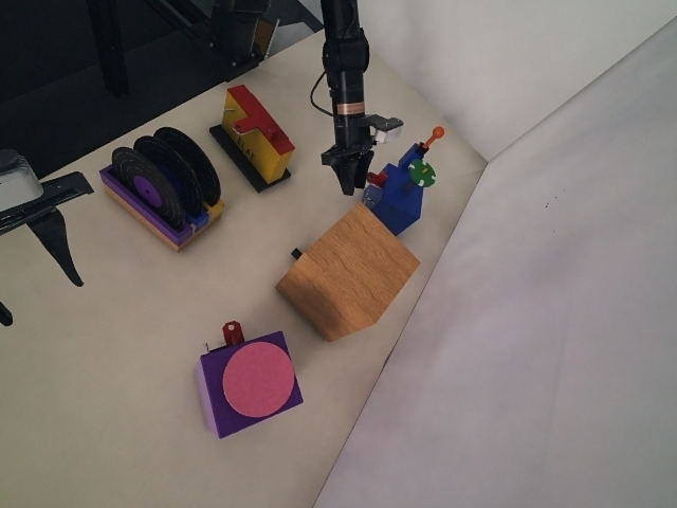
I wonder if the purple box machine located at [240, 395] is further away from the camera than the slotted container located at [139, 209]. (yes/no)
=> no
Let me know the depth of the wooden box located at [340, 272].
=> 520 millimeters
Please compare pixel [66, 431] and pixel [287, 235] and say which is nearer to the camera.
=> pixel [66, 431]
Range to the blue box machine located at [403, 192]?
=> 744 millimeters
